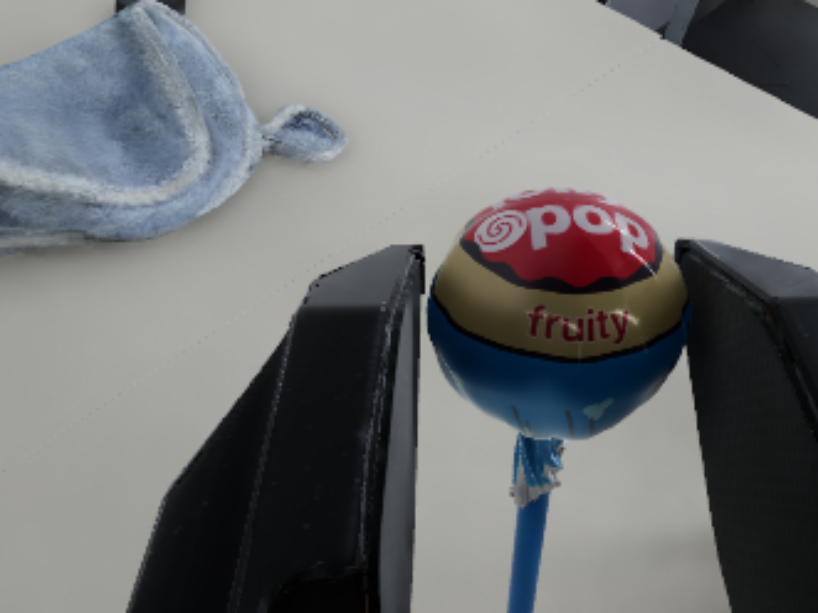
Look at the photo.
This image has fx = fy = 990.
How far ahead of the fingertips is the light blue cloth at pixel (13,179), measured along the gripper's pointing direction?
Approx. 0.267m.

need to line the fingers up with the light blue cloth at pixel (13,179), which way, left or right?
Left.

